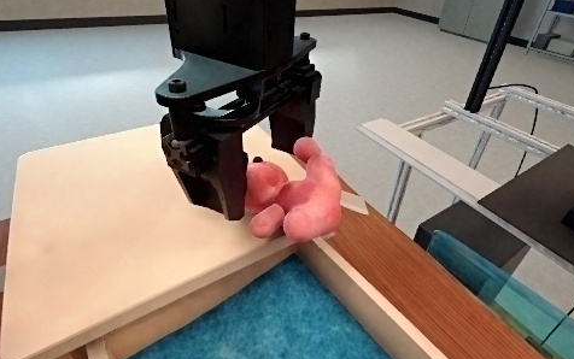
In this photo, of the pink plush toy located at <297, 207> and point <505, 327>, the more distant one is point <505, 327>.
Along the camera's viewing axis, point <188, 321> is 173 mm out.
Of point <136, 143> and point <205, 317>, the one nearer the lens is point <205, 317>.
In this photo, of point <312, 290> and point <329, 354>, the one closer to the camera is point <329, 354>.
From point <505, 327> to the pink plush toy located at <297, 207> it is 210 mm.
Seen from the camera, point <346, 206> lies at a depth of 329 mm.
